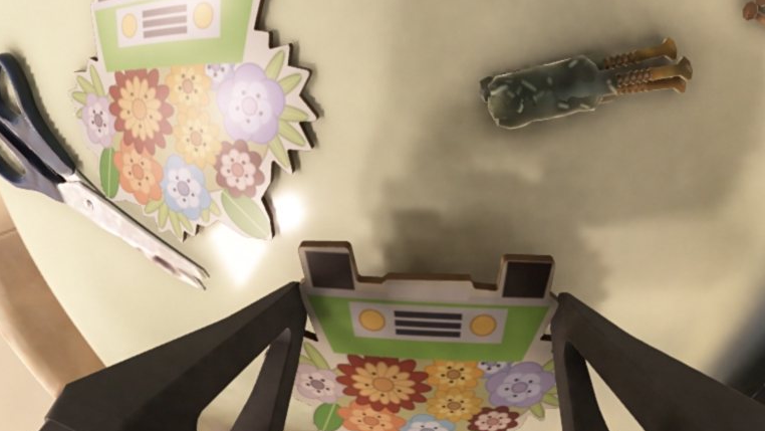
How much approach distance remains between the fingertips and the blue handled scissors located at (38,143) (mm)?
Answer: 25
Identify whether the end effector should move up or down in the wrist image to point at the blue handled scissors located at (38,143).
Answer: up
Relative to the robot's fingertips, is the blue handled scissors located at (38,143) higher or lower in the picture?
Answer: higher
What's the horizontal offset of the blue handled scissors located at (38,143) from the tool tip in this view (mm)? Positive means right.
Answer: -176
